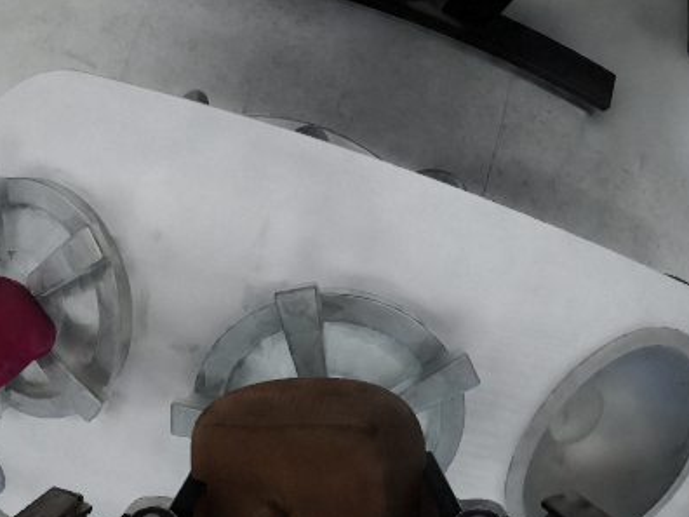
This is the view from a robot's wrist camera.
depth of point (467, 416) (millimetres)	209
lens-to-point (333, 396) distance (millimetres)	109
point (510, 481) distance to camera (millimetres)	211
